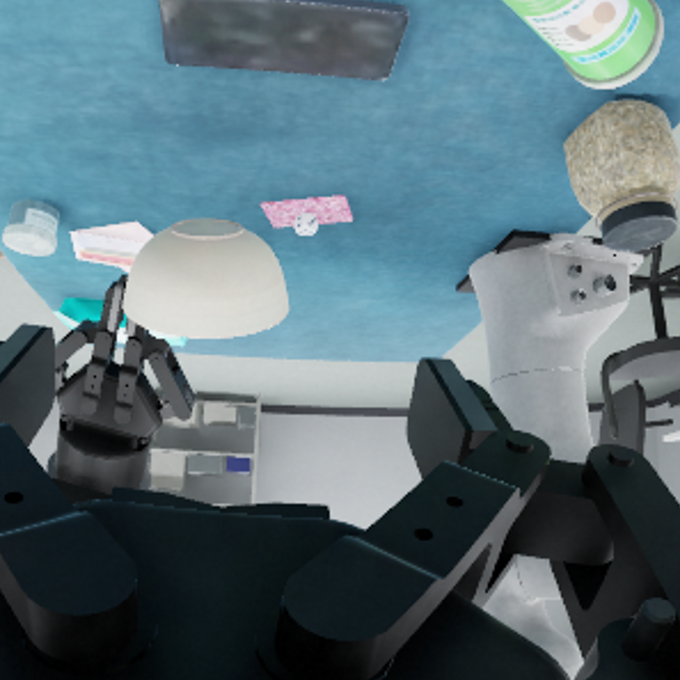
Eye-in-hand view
Depth of the black smartphone at (191, 26) from the viewer?
Answer:
approx. 36.4 centimetres
How far off is the jar at (598, 149) from whoever took this picture?
Answer:
approx. 46.4 centimetres
What's the distance from my viewpoint to point (484, 518)?
Answer:
approx. 8.2 centimetres
I need to know which is nearer the camera, point (486, 509) or point (571, 149).
Answer:
point (486, 509)
Roughly how much farther back than point (406, 21) is point (607, 122)?
Answer:
approx. 8.8 centimetres
What's the distance from my viewpoint to point (30, 220)?
Answer:
approx. 59.4 centimetres
